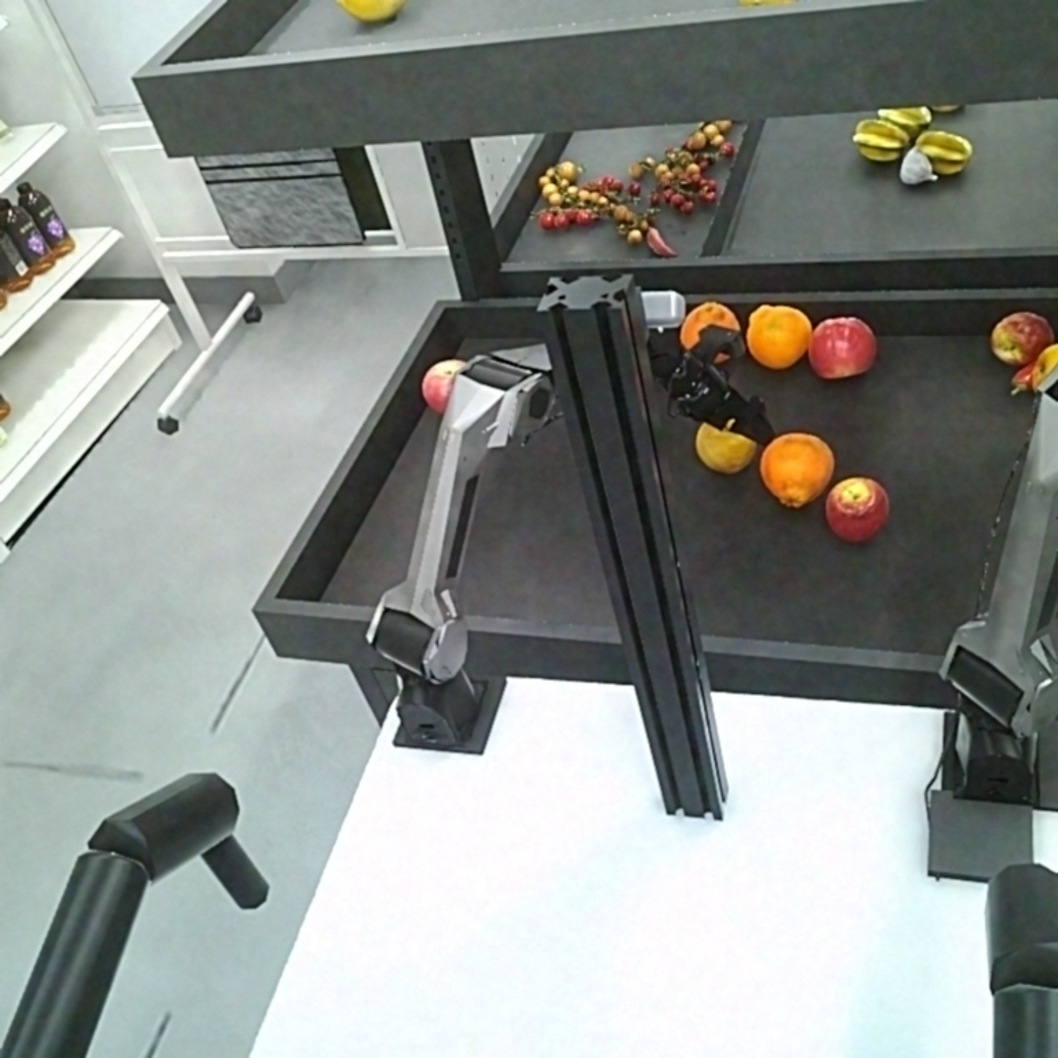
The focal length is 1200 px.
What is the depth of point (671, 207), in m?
2.292
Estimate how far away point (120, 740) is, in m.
2.575
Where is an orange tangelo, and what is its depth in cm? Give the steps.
Position in the image: (803, 470)
Edges: (772, 491), (822, 441)
Span in pixels = sqrt((822 - 772)^2 + (491 - 441)^2) = 71 px
Actual span: about 9.4 cm
Distance = focal length * actual span / span in pixels = 1200 * 9.4 / 71 = 158.9 cm
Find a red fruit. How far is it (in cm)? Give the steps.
Position in the image: (1029, 340)
Edges: (1010, 317), (1032, 360)
Span in pixels = sqrt((1032 - 1010)^2 + (360 - 317)^2) = 48 px
Actual span: about 7.0 cm
Distance = focal length * actual span / span in pixels = 1200 * 7.0 / 48 = 175.0 cm
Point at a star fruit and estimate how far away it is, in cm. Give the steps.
Position in the image: (948, 153)
Edges: (926, 133), (961, 168)
Span in pixels = sqrt((961 - 926)^2 + (168 - 133)^2) = 49 px
Actual span: about 9.0 cm
Distance = focal length * actual span / span in pixels = 1200 * 9.0 / 49 = 220.4 cm
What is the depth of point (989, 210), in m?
2.051
